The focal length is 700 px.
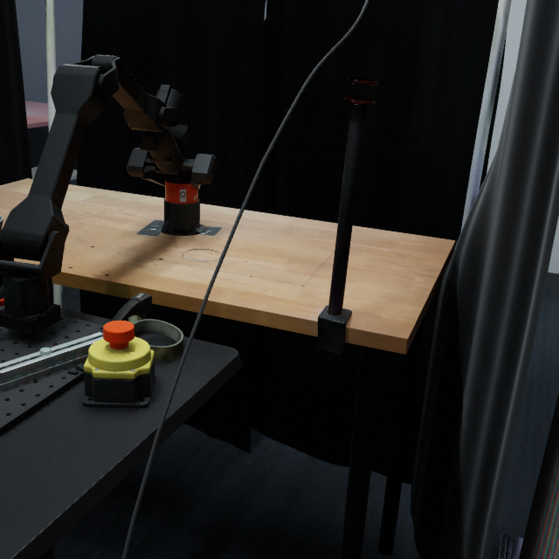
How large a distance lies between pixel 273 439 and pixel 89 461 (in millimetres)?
1615

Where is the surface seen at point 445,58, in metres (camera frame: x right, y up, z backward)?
(0.417, 0.553, -1.754)

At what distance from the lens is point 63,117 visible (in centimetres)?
104.9

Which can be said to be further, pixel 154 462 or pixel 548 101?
pixel 154 462

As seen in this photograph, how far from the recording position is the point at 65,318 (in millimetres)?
1099

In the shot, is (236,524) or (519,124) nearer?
(519,124)

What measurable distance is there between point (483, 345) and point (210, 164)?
652 millimetres

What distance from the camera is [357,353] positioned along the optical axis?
2080 millimetres

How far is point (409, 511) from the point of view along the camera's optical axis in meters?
2.032

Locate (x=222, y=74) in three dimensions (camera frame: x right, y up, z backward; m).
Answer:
(-0.157, 0.564, -1.927)

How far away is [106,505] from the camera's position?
6.524ft

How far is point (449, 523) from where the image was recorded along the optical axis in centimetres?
146.2

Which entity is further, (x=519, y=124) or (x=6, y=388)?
(x=519, y=124)

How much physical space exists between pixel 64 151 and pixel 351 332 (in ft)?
1.698

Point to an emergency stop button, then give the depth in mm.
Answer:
(112, 380), 868 mm

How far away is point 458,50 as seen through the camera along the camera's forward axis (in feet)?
5.652

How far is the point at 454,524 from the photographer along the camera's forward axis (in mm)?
1410

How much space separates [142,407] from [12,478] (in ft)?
0.609
